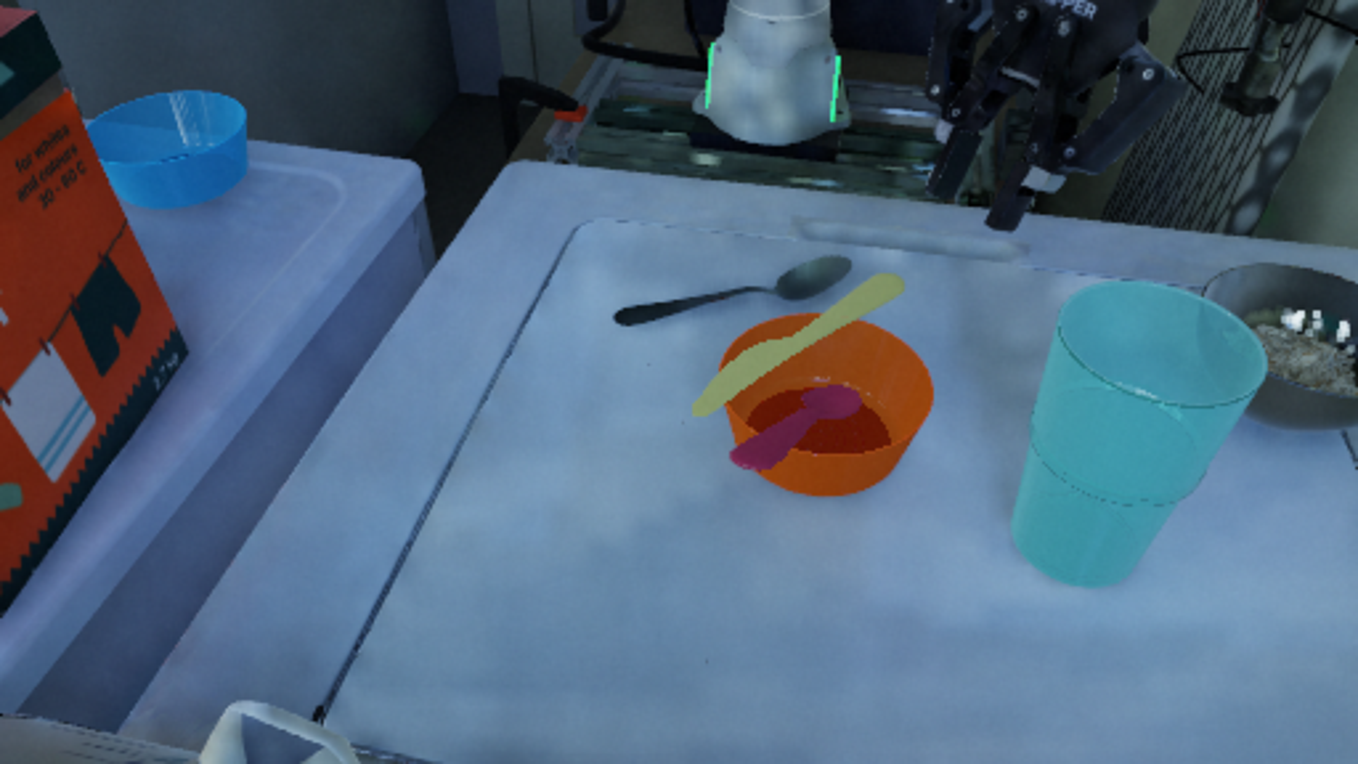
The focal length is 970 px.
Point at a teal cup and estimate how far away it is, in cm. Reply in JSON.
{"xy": [1144, 444], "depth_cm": 41.0}
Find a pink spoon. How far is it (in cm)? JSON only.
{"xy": [818, 399], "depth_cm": 58.1}
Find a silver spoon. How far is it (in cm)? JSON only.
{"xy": [818, 274], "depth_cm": 67.7}
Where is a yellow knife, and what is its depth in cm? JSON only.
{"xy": [812, 332], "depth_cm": 55.9}
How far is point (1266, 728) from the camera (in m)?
0.436
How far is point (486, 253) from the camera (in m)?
0.711
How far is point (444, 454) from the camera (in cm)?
55.9
